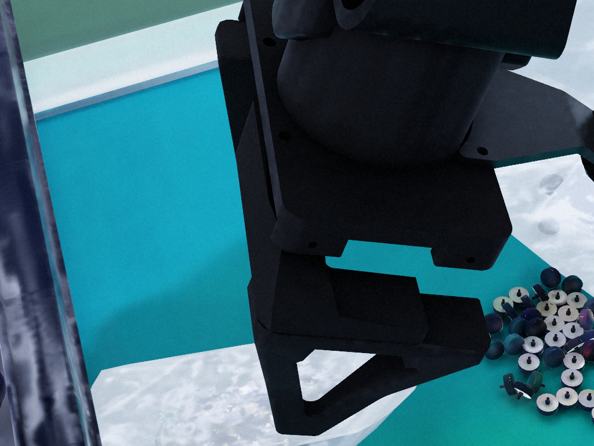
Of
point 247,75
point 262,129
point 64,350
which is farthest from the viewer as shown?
point 64,350

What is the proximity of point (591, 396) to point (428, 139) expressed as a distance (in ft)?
0.63

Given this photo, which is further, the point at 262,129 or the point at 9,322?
the point at 9,322

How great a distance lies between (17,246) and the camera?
19.22 inches

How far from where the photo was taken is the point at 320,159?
355 mm

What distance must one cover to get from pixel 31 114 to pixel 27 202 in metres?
0.07

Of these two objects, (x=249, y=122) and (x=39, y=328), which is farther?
(x=39, y=328)

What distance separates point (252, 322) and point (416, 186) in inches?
2.27

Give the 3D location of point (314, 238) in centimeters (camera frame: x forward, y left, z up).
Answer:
(34.3, -0.4, -0.4)

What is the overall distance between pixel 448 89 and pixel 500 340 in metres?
0.20

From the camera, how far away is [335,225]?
340 mm

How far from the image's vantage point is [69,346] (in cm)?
46.4

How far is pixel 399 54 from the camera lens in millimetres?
333

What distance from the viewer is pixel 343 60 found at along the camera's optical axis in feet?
1.12

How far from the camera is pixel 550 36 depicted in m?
0.32

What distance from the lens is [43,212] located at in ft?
1.67

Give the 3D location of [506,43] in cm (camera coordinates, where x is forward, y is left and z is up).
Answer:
(32.2, -5.1, 4.4)
